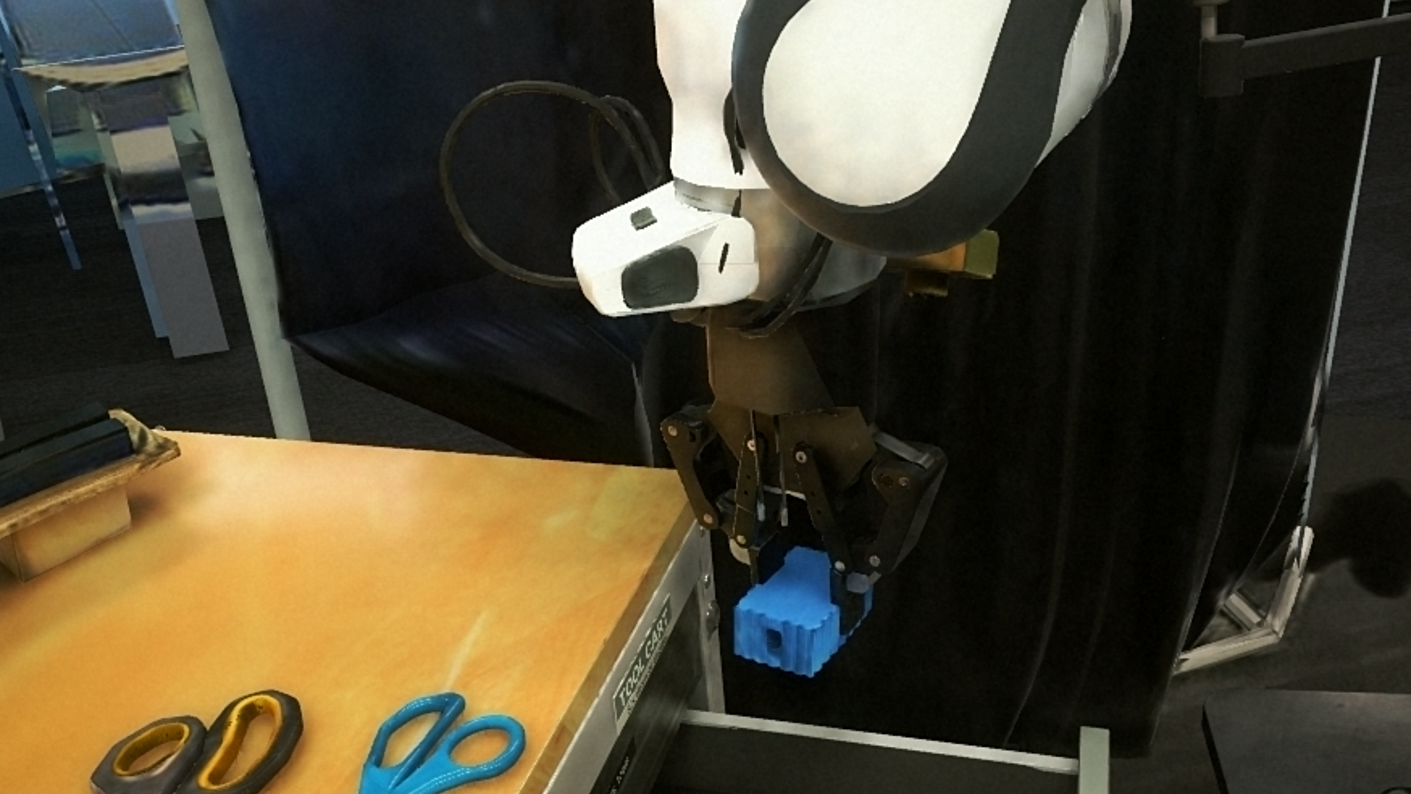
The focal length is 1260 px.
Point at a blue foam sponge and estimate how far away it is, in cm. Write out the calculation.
Position in the image: (798, 628)
Edges: (760, 584), (837, 647)
Size in the image = √((837 − 760)² + (647 − 584)²) = 99 px
True size ≈ 4.8 cm
Depth = focal length × true size ÷ size in the image = 1260 × 4.8 ÷ 99 = 61.1 cm
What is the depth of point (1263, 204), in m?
1.629
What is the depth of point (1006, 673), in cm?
167.9
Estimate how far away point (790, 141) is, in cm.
37.0
